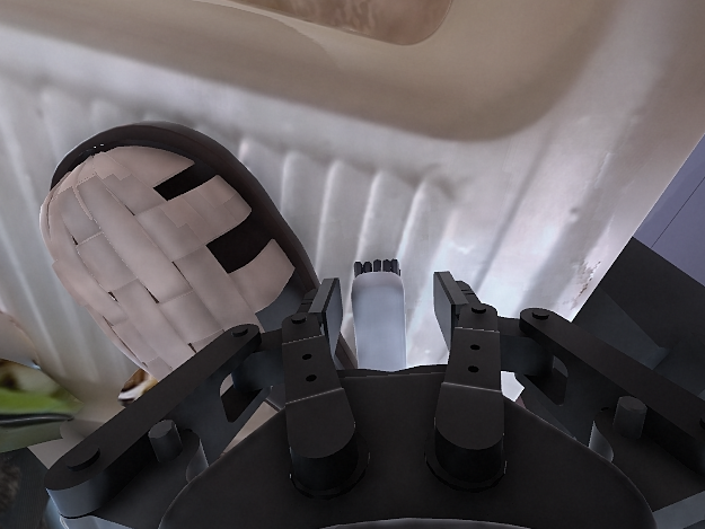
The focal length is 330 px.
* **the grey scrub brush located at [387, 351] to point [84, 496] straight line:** 12 centimeters
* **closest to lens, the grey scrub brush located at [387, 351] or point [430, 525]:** point [430, 525]
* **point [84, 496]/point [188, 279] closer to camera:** point [84, 496]
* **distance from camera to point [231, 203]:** 14 centimeters
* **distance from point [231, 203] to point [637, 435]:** 15 centimeters
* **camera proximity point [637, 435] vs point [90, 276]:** point [637, 435]
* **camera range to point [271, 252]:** 15 centimeters
